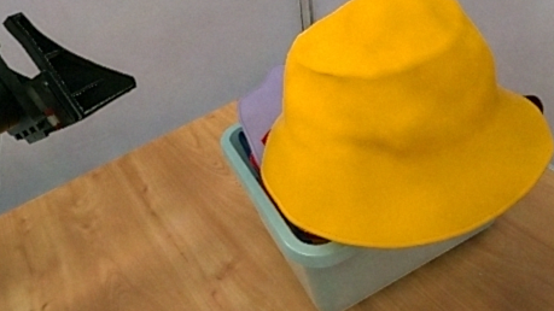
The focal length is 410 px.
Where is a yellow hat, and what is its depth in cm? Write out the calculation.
Position in the image: (437, 169)
Opposite edges: (282, 212), (492, 55)
Size in the image = √((492 - 282)² + (212 - 55)²) = 262 px
Real size ≈ 20.3 cm
Depth = focal length × real size / size in the image = 410 × 20.3 / 262 = 31.8 cm
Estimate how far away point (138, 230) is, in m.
0.57
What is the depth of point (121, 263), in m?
0.53
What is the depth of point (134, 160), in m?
0.69
